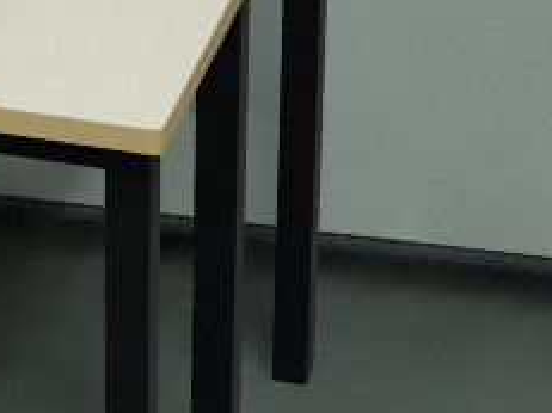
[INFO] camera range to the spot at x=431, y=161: 4.2 m
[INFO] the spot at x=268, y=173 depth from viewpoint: 4.2 m
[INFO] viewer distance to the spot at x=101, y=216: 4.2 m
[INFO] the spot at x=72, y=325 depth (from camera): 4.2 m
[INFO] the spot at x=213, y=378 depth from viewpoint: 3.6 m
